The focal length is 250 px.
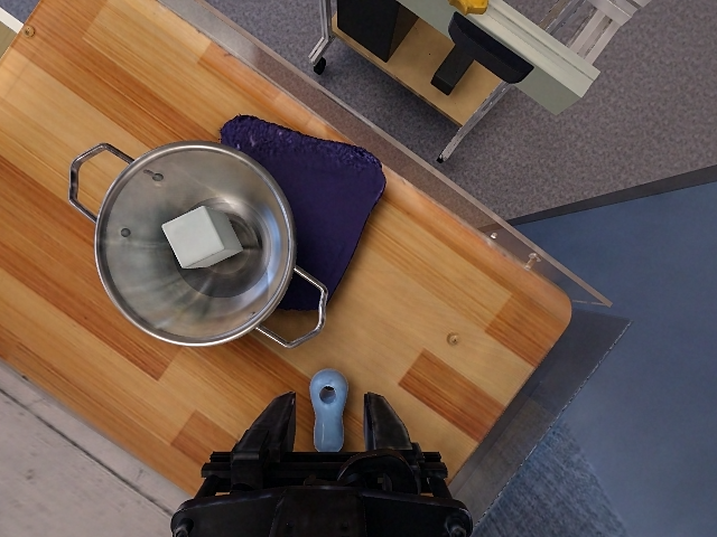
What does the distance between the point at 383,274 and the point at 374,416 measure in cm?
7.9

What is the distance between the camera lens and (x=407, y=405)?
167 millimetres

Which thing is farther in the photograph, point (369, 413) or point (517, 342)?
point (517, 342)

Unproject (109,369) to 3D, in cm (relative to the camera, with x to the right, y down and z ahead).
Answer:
(-16.3, 6.6, 15.5)

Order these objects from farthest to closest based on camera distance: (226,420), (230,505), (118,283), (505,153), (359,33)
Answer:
(505,153)
(359,33)
(226,420)
(118,283)
(230,505)

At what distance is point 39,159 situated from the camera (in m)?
0.150

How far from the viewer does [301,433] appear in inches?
6.43

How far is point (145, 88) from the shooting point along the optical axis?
0.153 meters

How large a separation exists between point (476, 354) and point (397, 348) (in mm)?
51

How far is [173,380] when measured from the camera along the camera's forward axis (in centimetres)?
15.8

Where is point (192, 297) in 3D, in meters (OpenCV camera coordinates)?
(-0.096, 0.017, 0.140)

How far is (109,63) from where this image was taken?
0.497ft

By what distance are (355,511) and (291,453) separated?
41mm

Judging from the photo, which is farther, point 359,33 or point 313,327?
point 359,33

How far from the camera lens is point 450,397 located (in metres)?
0.169

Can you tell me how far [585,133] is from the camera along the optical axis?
31.32 inches

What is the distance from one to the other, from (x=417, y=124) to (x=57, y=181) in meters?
0.805
